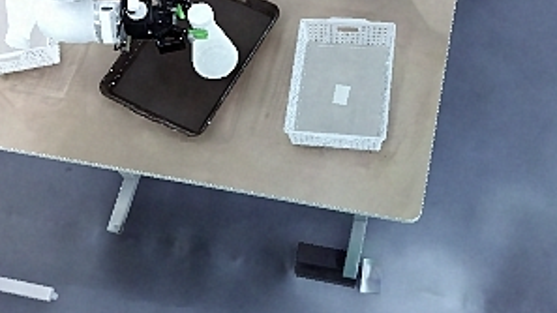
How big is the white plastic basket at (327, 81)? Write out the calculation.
True size ≈ 29.6 cm
Edge pixels: (333, 146), (345, 18)
Apparent size = sqrt((345 - 333)^2 + (146 - 18)^2) = 129 px
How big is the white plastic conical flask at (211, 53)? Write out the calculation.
True size ≈ 10.6 cm
Edge pixels: (200, 39), (228, 74)
Apparent size = sqrt((228 - 200)^2 + (74 - 39)^2) = 45 px
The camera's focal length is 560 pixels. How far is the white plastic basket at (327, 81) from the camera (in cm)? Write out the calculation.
Depth = focal length * true size / apparent size = 560 * 29.6 / 129 = 128.5 cm
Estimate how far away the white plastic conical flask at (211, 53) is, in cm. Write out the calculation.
Depth = focal length * true size / apparent size = 560 * 10.6 / 45 = 131.9 cm
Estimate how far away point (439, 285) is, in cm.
201.2
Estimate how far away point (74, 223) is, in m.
2.20
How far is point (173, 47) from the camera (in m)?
1.16
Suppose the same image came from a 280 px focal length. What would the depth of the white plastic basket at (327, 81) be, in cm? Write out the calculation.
Depth = focal length * true size / apparent size = 280 * 29.6 / 129 = 64.2 cm
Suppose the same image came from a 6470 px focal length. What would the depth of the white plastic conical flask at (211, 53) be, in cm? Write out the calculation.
Depth = focal length * true size / apparent size = 6470 * 10.6 / 45 = 1524.0 cm
